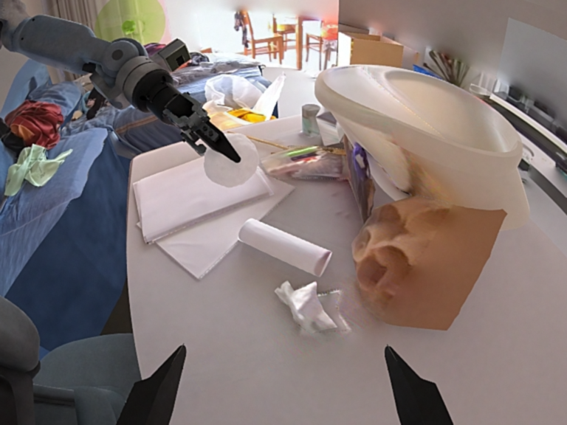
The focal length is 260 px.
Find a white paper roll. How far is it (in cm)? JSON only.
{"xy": [314, 257], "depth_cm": 33.3}
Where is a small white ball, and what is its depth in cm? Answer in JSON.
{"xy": [246, 151], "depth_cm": 28.5}
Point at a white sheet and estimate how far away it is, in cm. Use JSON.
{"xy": [204, 248], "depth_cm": 38.0}
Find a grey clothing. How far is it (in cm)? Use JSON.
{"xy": [192, 75], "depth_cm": 118.0}
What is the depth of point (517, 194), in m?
0.277
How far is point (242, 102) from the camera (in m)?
0.984
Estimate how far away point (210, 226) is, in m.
0.412
